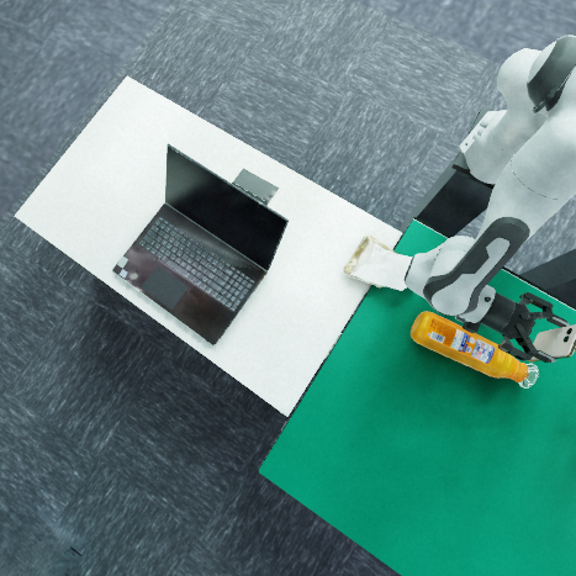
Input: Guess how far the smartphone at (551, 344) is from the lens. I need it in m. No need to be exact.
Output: 1.2 metres
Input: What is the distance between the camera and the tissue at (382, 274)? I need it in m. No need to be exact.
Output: 1.4 metres
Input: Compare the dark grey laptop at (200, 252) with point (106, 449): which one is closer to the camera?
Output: The dark grey laptop at (200, 252)
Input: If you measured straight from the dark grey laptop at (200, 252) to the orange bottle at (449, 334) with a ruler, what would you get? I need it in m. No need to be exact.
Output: 0.7 metres
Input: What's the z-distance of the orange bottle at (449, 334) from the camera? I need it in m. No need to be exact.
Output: 1.3 metres
